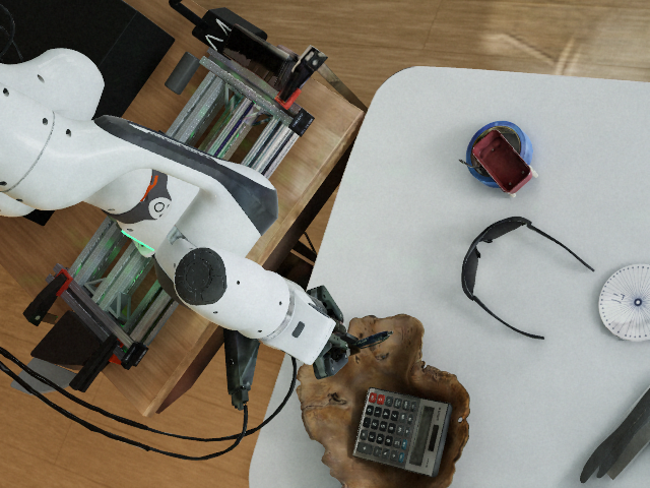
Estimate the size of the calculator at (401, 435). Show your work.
Actual span ~ 10.2 cm
Edges: (394, 467), (411, 395)
Span in the image = sqrt((411 - 394)**2 + (467 - 395)**2) = 74 px
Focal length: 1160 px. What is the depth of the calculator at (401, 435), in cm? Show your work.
Distance = focal length * actual span / span in the image = 1160 * 10.2 / 74 = 159.9 cm
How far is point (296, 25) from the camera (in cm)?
301.3
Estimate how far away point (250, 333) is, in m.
1.43
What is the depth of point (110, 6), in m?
2.08
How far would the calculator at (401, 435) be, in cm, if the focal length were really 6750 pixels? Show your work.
Distance = focal length * actual span / span in the image = 6750 * 10.2 / 74 = 930.4 cm
